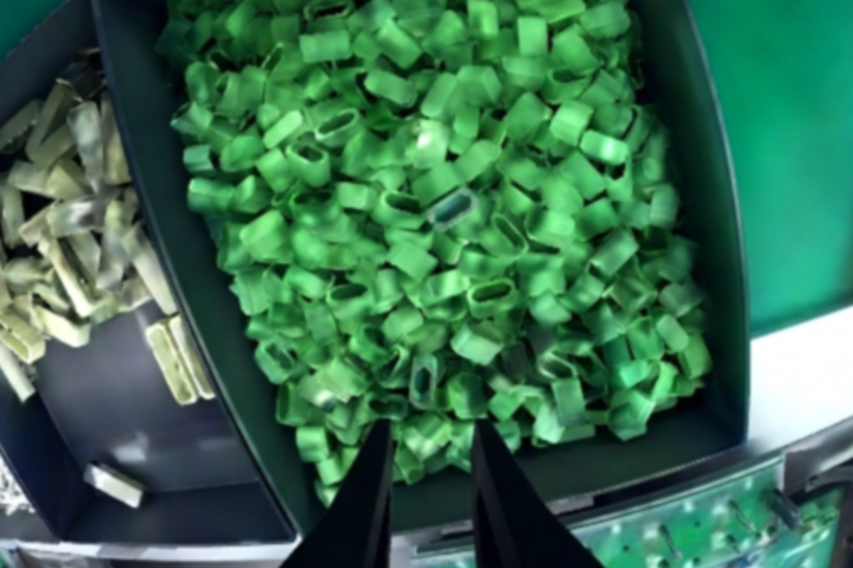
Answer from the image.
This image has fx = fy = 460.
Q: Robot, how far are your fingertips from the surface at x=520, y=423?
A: It's 7.1cm.
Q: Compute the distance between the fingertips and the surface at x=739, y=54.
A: My estimate: 17.6cm.
